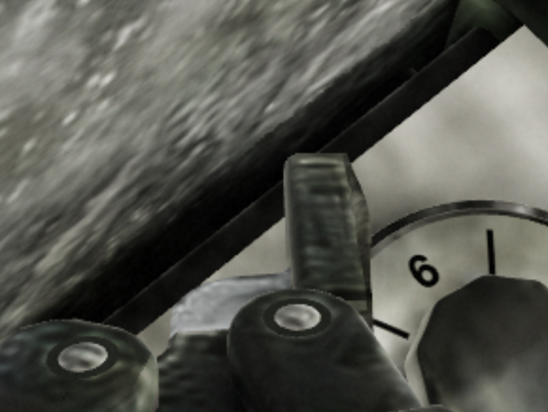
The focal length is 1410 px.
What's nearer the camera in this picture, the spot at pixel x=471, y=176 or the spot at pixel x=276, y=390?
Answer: The spot at pixel x=276, y=390.
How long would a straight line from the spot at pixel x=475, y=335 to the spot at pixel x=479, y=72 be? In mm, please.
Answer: 46 millimeters.
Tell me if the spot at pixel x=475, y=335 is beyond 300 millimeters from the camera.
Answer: No.
